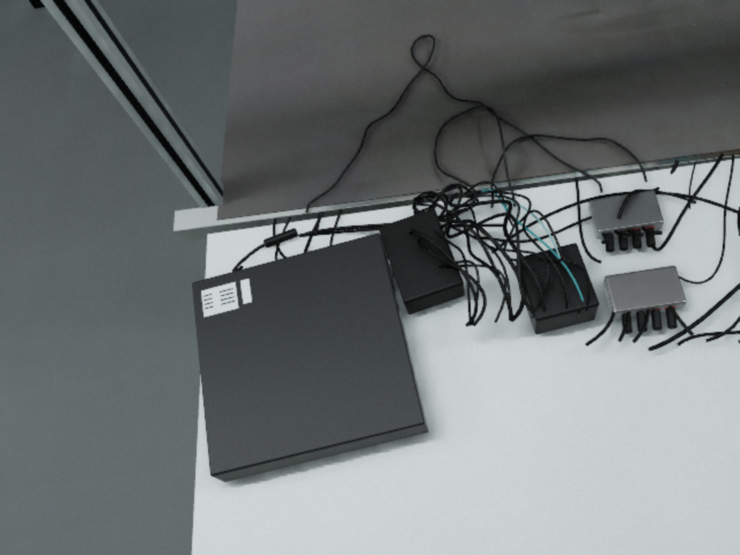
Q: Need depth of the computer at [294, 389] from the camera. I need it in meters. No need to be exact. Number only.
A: 1.0
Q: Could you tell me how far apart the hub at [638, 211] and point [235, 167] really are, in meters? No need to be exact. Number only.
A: 0.7
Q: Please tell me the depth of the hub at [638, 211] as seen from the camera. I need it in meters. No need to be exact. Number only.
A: 1.1
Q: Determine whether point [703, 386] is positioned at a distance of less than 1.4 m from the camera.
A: Yes
